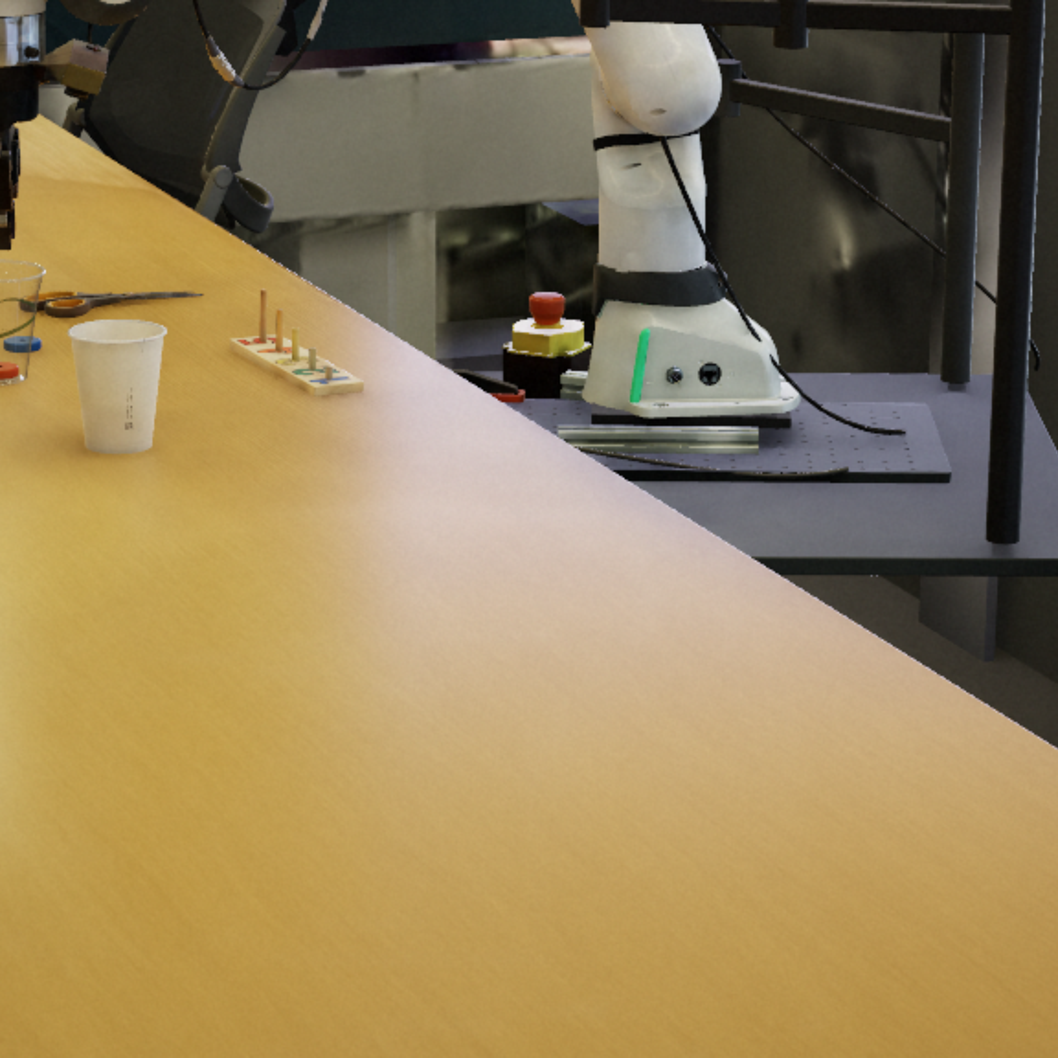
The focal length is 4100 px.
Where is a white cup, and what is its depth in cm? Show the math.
Pixel: (105, 393)
Opposite edges: (77, 386), (157, 386)
Size in pixels = 157 - 77 = 80 px
Real size ≈ 7.3 cm
Distance = focal length × real size / size in pixels = 4100 × 7.3 / 80 = 374.1 cm
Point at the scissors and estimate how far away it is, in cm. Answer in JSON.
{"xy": [56, 309], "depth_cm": 425.7}
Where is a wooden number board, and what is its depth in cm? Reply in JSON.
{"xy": [302, 364], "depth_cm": 404.2}
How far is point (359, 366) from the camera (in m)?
4.086
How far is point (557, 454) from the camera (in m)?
3.775
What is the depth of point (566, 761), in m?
2.956
